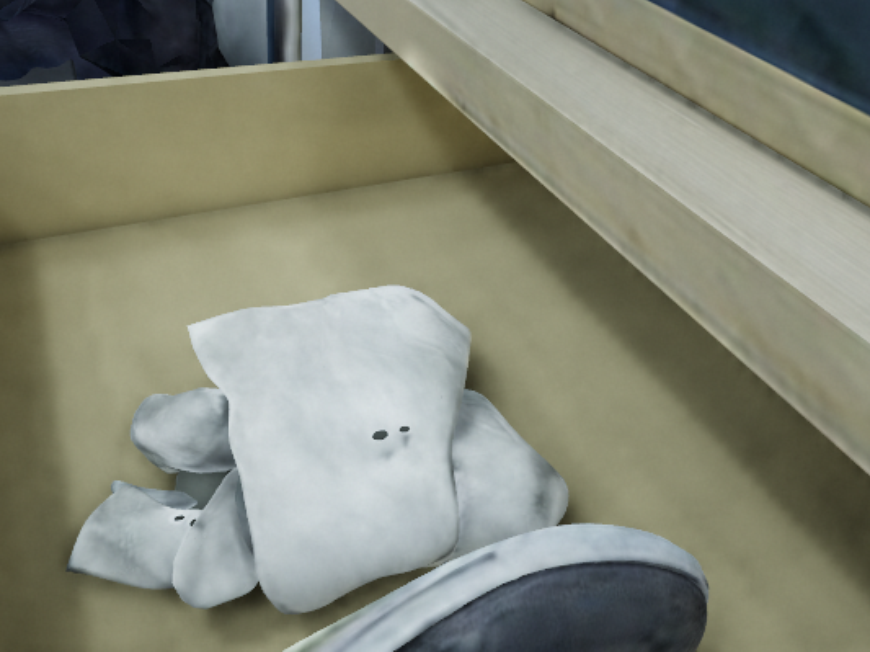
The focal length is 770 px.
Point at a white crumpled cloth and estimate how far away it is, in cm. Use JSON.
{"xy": [310, 446], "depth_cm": 31.9}
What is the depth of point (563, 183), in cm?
34.9
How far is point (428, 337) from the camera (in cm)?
38.7
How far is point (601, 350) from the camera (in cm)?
47.2
